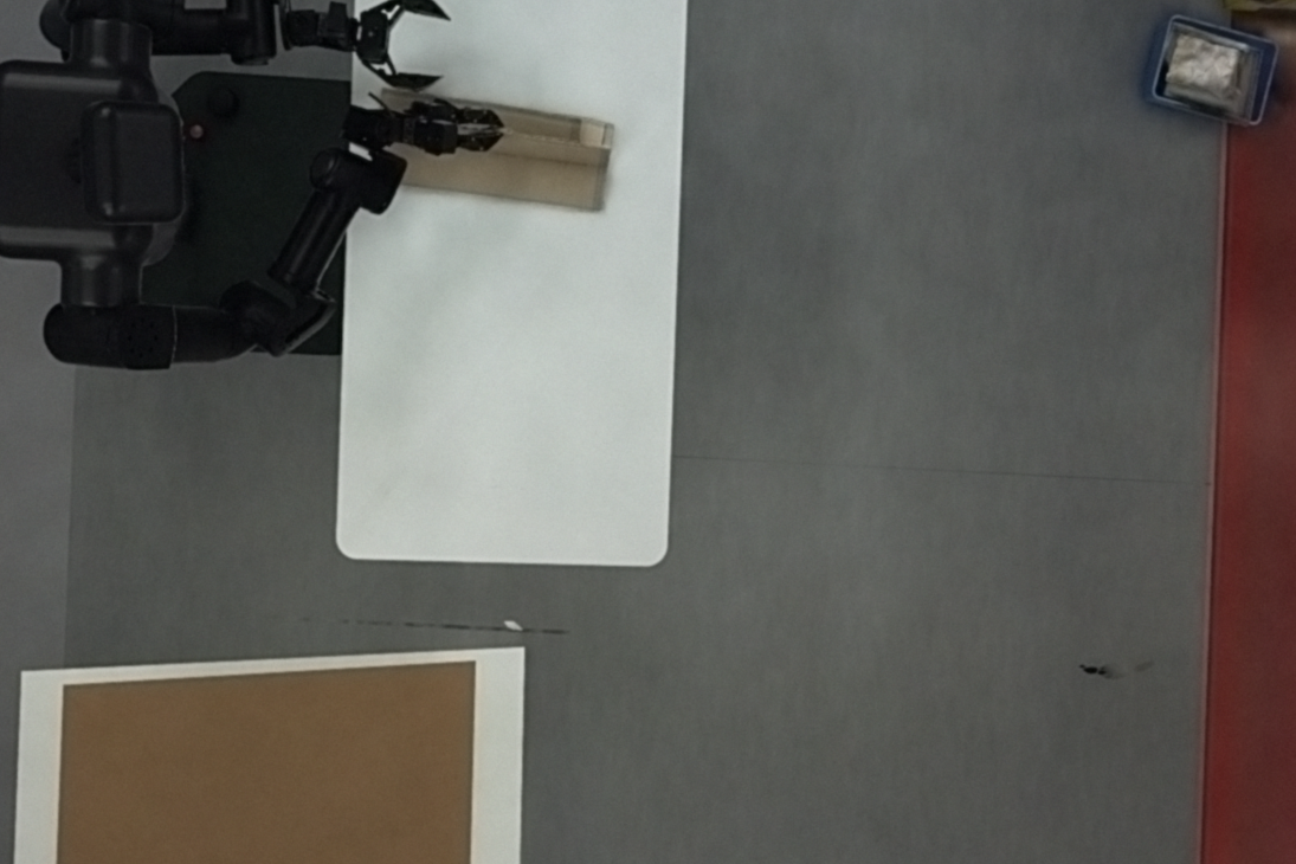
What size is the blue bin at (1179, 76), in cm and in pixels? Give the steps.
Real size ≈ 29.8 cm
Edges: (1151, 54), (1268, 86)
Size in the image = sqrt((1268 - 1151)^2 + (86 - 54)^2) = 121 px
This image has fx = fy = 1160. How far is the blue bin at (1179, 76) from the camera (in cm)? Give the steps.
Depth = focal length * real size / size in the image = 1160 * 29.8 / 121 = 285.7 cm
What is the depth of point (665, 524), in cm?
212.0
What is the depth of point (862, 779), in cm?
294.2
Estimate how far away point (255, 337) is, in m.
1.781
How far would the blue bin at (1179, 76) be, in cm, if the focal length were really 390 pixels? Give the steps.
Depth = focal length * real size / size in the image = 390 * 29.8 / 121 = 96.0 cm
